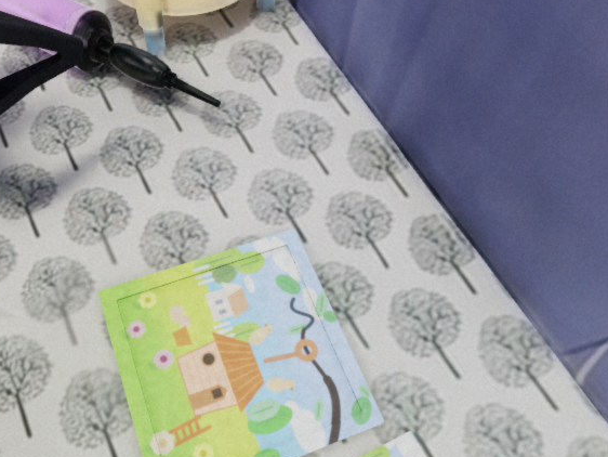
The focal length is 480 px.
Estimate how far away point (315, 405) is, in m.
0.31
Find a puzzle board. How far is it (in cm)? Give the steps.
Location: (230, 358)
Edges: (127, 402), (336, 319)
Span in the image = √((336 - 127)² + (402 - 319)²) = 225 px
Actual span ≈ 14.7 cm
Depth = focal length · actual span / span in the image = 480 · 14.7 / 225 = 31.4 cm
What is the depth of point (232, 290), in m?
0.34
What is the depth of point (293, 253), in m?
0.35
